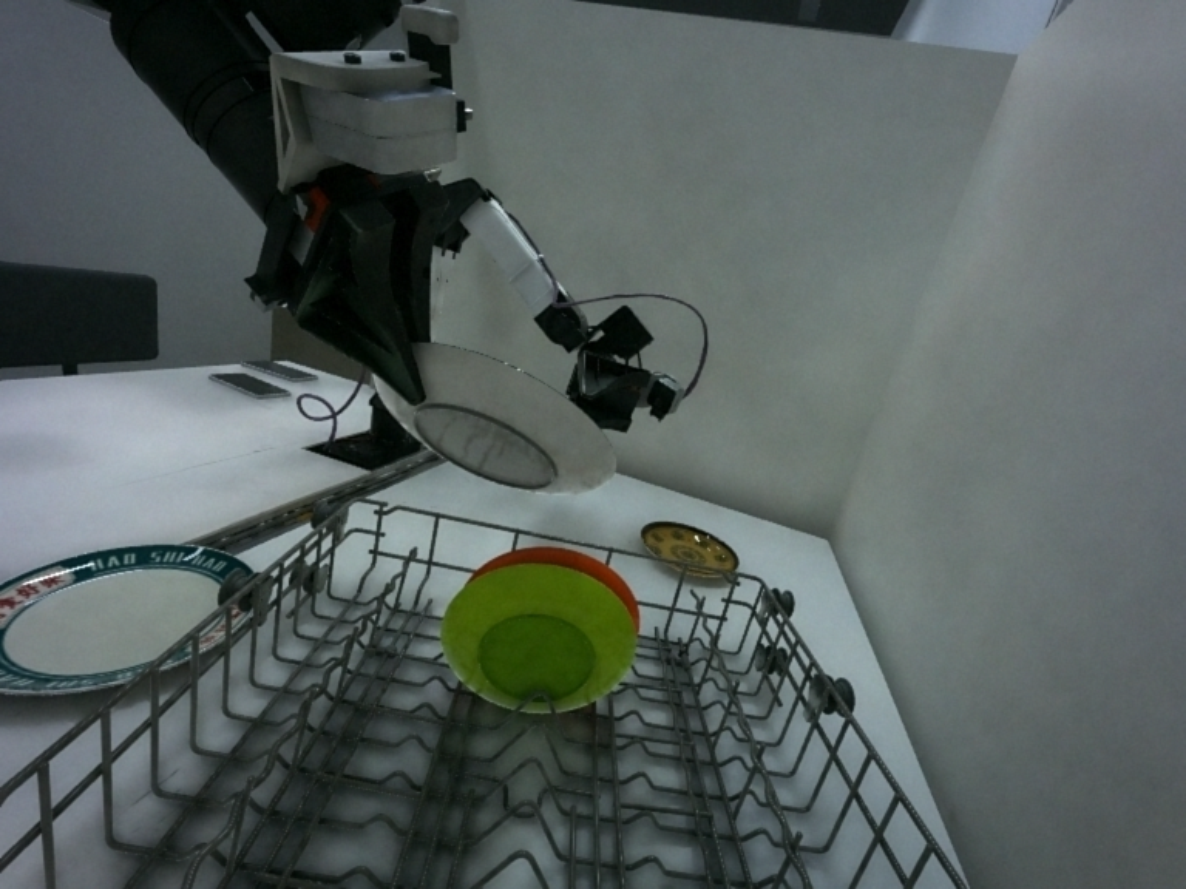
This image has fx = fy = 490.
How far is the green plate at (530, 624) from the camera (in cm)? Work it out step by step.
Physical span ≈ 14.9 cm
Edges: (440, 630), (636, 644)
Apparent span = √((636 - 440)² + (644 - 630)²) = 196 px
Distance from the camera = focal length × physical span / apparent span = 490 × 14.9 / 196 = 37.2 cm
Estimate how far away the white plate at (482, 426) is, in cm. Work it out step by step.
Physical span ≈ 13.9 cm
Edges: (423, 385), (611, 479)
Apparent span = √((611 - 423)² + (479 - 385)²) = 210 px
Distance from the camera = focal length × physical span / apparent span = 490 × 13.9 / 210 = 32.4 cm
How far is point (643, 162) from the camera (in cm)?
92.9
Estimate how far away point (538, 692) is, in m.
0.380
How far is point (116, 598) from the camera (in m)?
0.423
